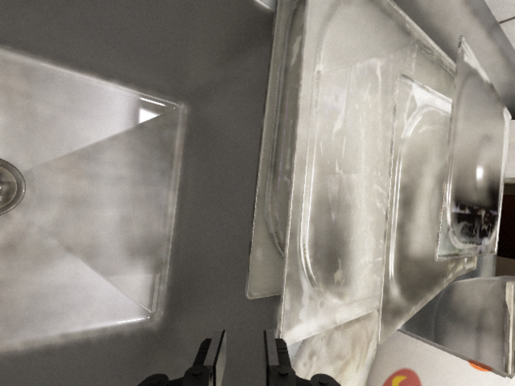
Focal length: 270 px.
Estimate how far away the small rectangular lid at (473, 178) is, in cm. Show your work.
Physical span ≈ 27.1 cm
Endpoints: (465, 257), (486, 72)
Apparent span = √((486 − 465)² + (257 − 72)²) = 186 px
Depth = focal length × physical span ÷ apparent span = 270 × 27.1 ÷ 186 = 39.3 cm
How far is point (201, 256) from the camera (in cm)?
37.4
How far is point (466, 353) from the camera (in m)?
0.38
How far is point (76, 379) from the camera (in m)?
0.31
